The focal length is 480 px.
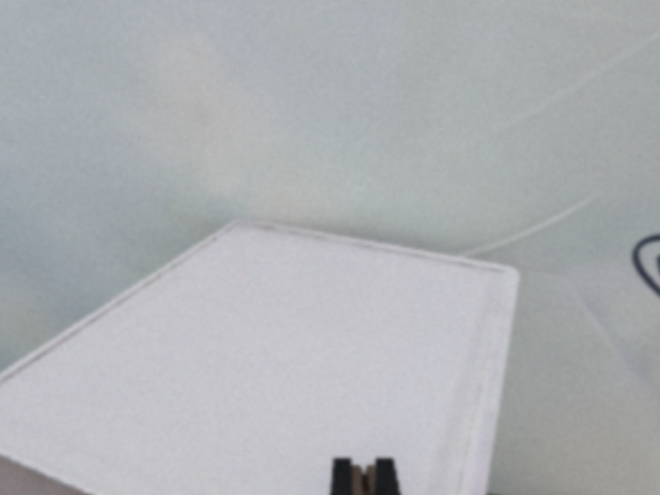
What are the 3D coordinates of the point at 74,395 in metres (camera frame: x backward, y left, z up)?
(-0.172, 0.094, -0.057)

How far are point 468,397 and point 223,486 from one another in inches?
3.56

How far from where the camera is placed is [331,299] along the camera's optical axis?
0.753ft

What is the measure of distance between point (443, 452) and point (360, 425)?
0.03 m

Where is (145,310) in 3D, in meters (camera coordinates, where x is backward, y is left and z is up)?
(-0.222, 0.085, -0.033)

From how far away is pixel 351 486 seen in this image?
9.4cm

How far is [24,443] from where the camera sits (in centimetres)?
15.0

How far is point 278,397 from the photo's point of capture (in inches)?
6.68

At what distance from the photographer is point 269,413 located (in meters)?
0.16

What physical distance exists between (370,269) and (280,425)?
4.53 inches

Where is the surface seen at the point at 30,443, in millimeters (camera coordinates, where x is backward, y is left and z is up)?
(-150, 97, -66)

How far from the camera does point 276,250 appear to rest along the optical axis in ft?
0.90

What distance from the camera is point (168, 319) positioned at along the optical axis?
0.21 m

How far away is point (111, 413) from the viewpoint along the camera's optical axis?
0.16 metres

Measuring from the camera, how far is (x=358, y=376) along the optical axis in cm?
17.9

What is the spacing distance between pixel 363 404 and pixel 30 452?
0.11m
